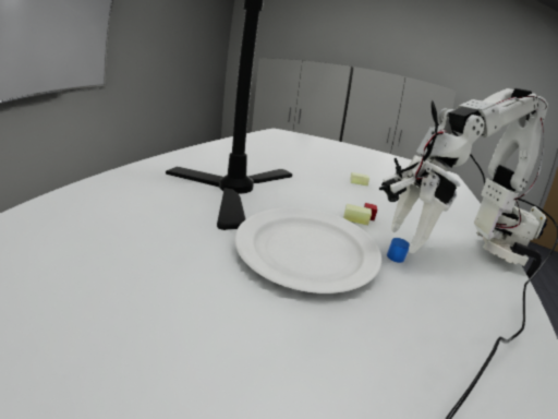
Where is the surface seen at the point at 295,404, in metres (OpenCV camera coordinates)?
(0.011, 0.127, 0.140)

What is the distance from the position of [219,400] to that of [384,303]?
17.5 cm

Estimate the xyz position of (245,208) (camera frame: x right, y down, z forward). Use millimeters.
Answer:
(-49, -1, 387)

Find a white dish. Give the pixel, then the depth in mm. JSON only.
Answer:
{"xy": [289, 235], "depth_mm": 332}

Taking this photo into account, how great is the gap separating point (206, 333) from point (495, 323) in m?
0.296

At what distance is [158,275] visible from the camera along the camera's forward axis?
0.771 ft

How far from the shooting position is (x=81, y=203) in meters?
0.336

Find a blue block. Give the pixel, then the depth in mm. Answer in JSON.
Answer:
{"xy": [395, 249], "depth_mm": 298}

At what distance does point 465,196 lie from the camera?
605 mm

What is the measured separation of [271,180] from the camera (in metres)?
0.506

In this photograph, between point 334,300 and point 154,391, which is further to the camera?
point 334,300

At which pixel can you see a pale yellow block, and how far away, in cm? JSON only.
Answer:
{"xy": [351, 210], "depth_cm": 38.1}

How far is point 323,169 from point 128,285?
1.657 feet

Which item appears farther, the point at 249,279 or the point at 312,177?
the point at 312,177

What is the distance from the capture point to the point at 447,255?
0.324 m

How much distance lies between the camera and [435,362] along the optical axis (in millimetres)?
169

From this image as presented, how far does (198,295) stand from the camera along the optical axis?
0.727 feet

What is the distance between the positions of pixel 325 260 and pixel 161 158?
1.525 feet

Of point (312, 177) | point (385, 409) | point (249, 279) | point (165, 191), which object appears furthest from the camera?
point (312, 177)

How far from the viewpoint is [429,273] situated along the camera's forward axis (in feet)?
0.934
